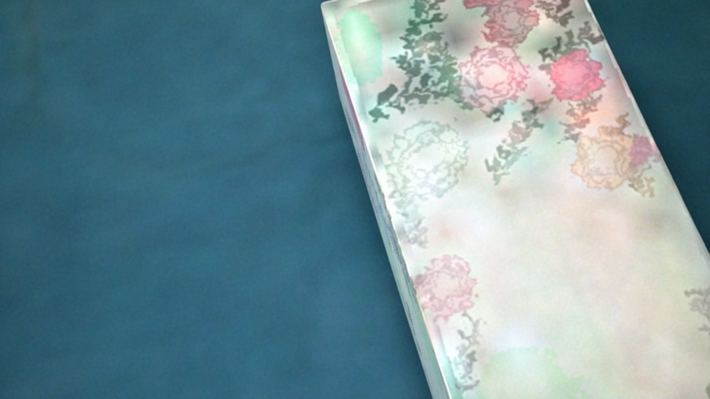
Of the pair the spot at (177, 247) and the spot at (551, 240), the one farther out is the spot at (177, 247).
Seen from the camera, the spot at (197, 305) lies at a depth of 32.8 cm.
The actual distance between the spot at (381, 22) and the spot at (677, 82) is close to 8.2 cm.
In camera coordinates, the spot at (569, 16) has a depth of 31.4 cm.
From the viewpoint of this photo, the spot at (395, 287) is 32.6 cm away.
